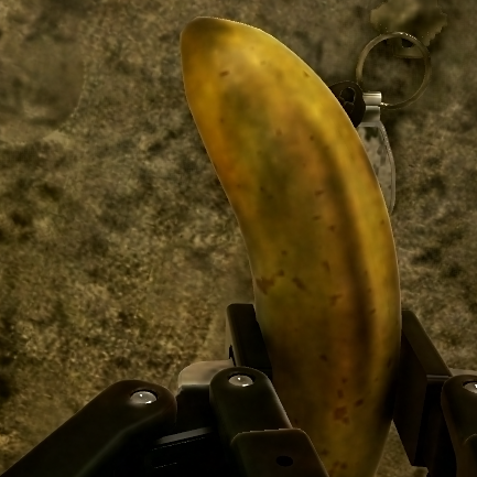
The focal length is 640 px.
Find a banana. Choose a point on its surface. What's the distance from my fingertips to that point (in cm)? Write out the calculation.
Where the fingertips would meet: at (314, 338), depth ≈ 17.0 cm
Banana: at (320, 344), depth ≈ 14.1 cm
Forward = object depth - fingertip depth = 14.1 - 17.0 = -2.9 cm
Right of the fingertips ≈ -0.4 cm
Down from the fingertips ≈ -0.2 cm
Total distance = √(forward² + right² + down²) = √((-2.9)² + (-0.4)² + (-0.2)²) = 2.9 cm
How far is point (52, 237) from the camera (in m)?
0.242
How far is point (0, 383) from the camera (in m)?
0.256
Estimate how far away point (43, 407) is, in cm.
25.8
